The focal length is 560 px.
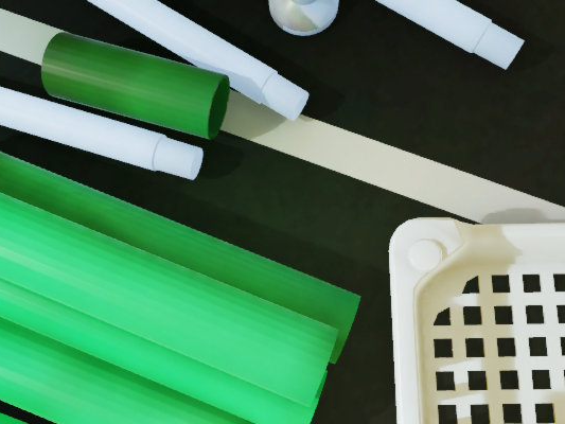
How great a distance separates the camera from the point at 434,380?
242 mm

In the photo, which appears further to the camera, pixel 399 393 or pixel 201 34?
pixel 201 34

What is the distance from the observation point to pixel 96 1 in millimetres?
275

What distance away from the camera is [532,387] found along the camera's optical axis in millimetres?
239

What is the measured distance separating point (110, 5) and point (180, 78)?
63 millimetres

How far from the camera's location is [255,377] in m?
0.200

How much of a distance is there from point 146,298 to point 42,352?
5.9cm

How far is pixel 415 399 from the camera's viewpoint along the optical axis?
0.672 ft

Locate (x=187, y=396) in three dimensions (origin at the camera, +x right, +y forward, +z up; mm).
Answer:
(-38, 226, -75)

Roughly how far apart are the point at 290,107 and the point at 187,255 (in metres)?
0.083

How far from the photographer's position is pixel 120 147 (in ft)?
0.835

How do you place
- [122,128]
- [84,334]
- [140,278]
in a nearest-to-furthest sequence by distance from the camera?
1. [140,278]
2. [84,334]
3. [122,128]

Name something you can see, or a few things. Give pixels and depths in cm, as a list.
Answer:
- white basket (434, 258): 21.2 cm
- white rod (78, 129): 25.6 cm
- long green rod (175, 295): 20.3 cm
- short green rod (187, 105): 24.4 cm

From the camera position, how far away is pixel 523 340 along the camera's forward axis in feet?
0.798

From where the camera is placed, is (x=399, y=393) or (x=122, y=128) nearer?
(x=399, y=393)

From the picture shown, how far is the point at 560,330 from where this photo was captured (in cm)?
24.4

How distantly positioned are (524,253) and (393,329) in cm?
7.9

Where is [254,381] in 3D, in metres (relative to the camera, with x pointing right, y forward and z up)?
(-0.010, 0.202, -0.061)
